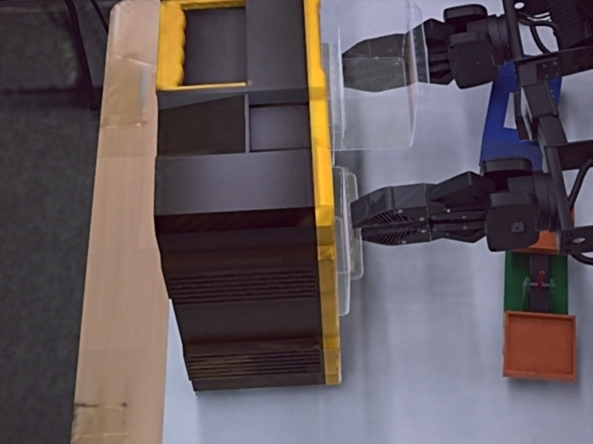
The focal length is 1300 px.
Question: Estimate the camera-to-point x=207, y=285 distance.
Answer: 1.12 meters.

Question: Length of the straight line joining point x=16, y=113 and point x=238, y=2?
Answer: 1.23 meters.

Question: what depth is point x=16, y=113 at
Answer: 2.34 meters.

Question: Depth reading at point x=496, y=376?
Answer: 1.32 meters.

